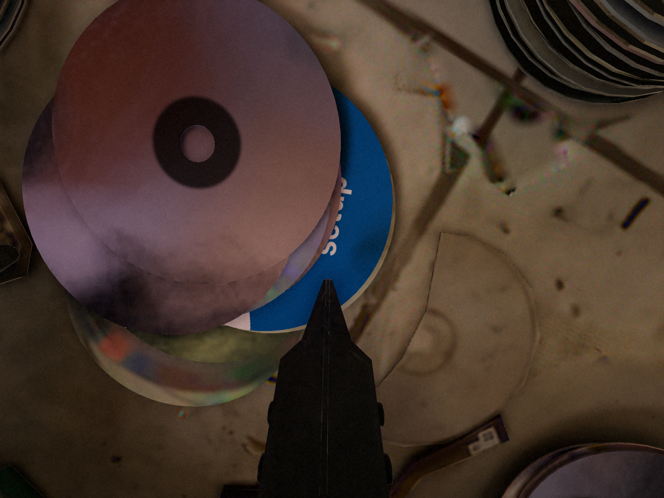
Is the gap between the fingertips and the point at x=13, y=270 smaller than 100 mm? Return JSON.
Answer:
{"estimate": false}
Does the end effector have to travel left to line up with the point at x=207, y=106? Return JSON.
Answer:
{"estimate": true}
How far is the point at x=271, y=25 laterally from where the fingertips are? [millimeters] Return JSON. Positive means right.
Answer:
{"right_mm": -23}
